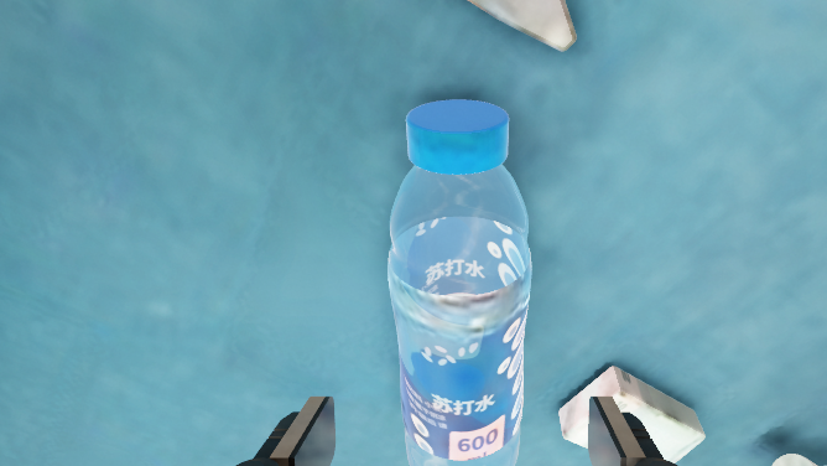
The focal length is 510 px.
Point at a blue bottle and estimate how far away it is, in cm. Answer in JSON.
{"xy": [477, 340], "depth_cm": 22.3}
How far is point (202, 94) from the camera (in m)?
0.234
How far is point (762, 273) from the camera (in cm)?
28.8
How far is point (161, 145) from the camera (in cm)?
24.7
